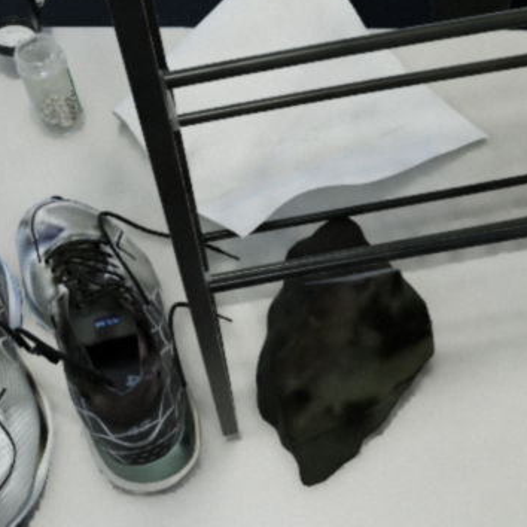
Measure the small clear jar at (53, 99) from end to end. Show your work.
Real size ≈ 10.5 cm
Opposite edges: (32, 35), (65, 135)
Size in pixels = √((65 - 32)² + (135 - 35)²) = 105 px
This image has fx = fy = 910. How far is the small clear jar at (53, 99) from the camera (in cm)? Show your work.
Distance = focal length × real size / size in pixels = 910 × 10.5 / 105 = 91.0 cm
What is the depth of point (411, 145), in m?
0.859
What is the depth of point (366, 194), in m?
0.857
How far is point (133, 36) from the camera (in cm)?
37.1
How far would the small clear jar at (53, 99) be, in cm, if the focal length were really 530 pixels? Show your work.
Distance = focal length × real size / size in pixels = 530 × 10.5 / 105 = 53.0 cm
